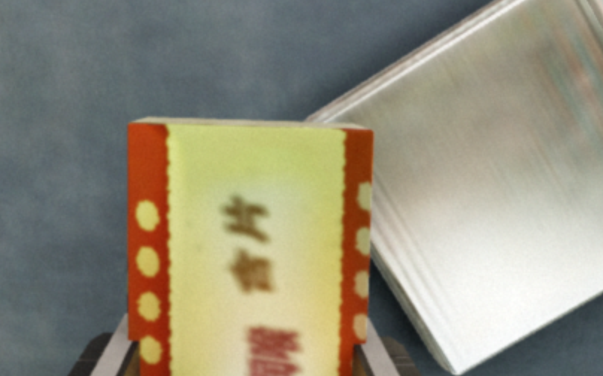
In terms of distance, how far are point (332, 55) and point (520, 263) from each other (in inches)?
3.66

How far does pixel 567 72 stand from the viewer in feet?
0.640

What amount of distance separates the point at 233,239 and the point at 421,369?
4.99 inches

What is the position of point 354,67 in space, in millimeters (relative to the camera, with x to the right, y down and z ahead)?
(18, -42, 206)

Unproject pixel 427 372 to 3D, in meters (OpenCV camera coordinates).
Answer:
(0.046, 0.068, 0.226)

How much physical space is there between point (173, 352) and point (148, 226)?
0.030 metres

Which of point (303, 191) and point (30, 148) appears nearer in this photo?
point (303, 191)

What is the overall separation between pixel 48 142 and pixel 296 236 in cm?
11.5

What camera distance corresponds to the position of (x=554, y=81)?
19.5 cm

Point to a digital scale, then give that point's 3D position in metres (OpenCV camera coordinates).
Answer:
(488, 239), at (0.060, 0.017, 0.201)

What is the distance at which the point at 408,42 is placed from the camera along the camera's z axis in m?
0.207

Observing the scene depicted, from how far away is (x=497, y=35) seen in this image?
0.191 meters

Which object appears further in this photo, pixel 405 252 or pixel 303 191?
pixel 405 252

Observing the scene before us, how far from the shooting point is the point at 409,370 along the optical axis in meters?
0.132

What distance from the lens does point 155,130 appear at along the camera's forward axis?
122 millimetres

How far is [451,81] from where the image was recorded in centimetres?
19.2

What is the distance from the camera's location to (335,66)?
0.205 metres
